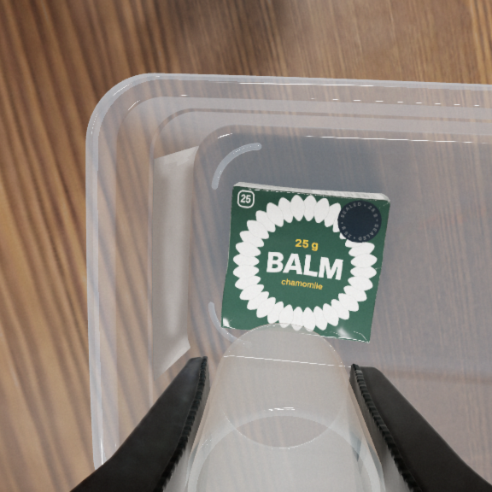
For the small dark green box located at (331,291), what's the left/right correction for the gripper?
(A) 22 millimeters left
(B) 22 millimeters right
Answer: (B)
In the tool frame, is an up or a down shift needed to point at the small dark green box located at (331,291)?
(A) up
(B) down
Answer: (B)
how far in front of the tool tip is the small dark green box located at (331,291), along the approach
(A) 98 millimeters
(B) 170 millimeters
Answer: (A)
